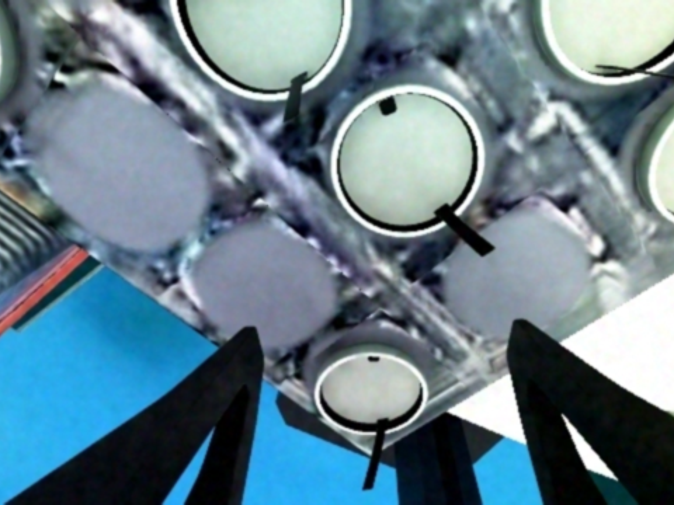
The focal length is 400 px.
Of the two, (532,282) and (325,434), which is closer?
(532,282)

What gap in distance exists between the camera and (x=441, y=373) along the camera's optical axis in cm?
17.4

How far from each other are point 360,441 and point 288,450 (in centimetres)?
149.8

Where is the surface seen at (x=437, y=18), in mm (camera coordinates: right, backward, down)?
(28, -111, -65)

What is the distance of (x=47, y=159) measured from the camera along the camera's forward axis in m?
0.140

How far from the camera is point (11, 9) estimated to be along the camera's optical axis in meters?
0.121

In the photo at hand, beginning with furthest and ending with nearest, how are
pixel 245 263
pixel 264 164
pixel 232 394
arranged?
pixel 245 263 → pixel 264 164 → pixel 232 394

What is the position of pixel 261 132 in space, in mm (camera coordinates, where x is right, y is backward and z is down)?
(-24, -132, -39)

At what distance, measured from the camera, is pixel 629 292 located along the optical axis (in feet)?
0.481

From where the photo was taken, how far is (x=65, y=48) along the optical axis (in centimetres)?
12.4

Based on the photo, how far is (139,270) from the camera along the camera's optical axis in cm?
15.8

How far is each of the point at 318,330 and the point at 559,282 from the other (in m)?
0.097

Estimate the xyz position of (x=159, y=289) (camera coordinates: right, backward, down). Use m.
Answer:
(-0.067, -0.158, 0.014)

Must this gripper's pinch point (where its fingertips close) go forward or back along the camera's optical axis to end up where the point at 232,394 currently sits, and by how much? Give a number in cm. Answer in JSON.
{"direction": "back", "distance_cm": 1.8}

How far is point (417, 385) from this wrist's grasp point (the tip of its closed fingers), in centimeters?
7.3

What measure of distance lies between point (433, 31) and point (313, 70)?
0.036 m

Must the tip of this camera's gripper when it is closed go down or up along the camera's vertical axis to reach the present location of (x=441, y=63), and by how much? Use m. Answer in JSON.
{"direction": "up", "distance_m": 0.080}

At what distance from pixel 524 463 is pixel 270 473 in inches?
38.56

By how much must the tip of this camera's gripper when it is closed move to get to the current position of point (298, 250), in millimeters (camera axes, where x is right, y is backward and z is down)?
(-27, -40, -25)

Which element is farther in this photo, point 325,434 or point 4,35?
point 325,434

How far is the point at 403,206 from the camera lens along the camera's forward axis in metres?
0.135

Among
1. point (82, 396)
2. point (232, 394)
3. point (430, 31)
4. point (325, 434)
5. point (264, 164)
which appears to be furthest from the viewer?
point (82, 396)

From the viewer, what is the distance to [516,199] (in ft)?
0.437

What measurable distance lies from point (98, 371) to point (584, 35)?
1602 millimetres

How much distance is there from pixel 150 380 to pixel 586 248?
4.938ft

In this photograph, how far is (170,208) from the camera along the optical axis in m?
0.146

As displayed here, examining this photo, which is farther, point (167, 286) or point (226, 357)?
point (167, 286)
